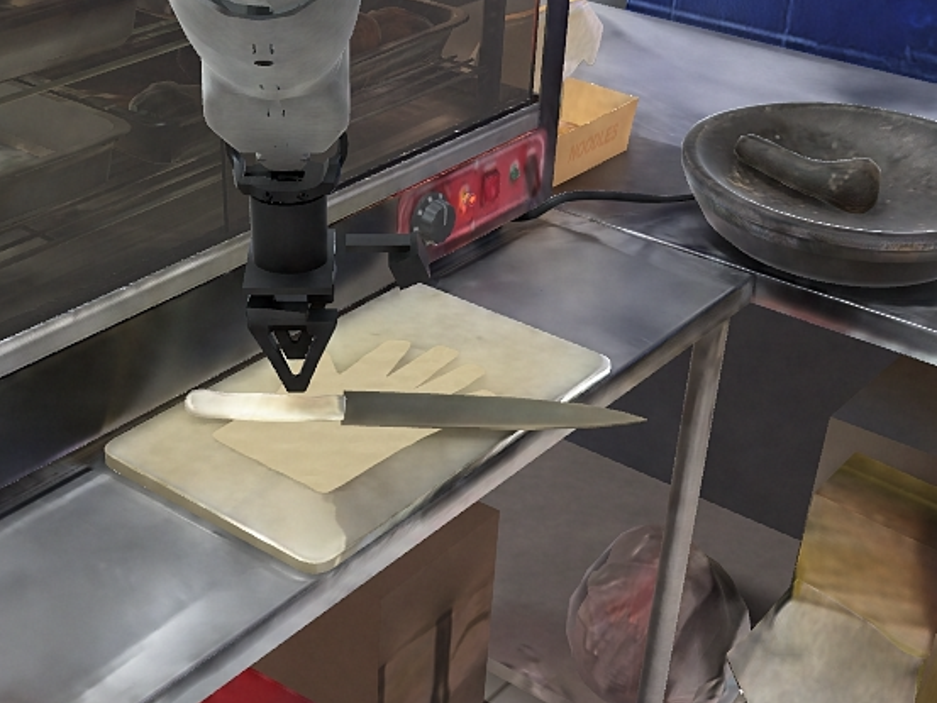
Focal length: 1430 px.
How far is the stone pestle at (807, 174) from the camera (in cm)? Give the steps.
Actual span: about 15.1 cm
Opposite edges: (739, 160), (879, 190)
Span in pixels = sqrt((879 - 739)^2 + (190 - 160)^2) = 143 px
Distance = focal length * actual span / span in pixels = 1430 * 15.1 / 143 = 151.0 cm
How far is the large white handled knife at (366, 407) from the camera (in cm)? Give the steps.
Actual span: about 37.1 cm
Opposite edges: (185, 402), (641, 417)
Span in pixels = sqrt((641 - 185)^2 + (417 - 402)^2) = 456 px
Distance = focal length * actual span / span in pixels = 1430 * 37.1 / 456 = 116.3 cm
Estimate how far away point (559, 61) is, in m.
1.424
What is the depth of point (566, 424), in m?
1.154
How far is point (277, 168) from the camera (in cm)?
101.1
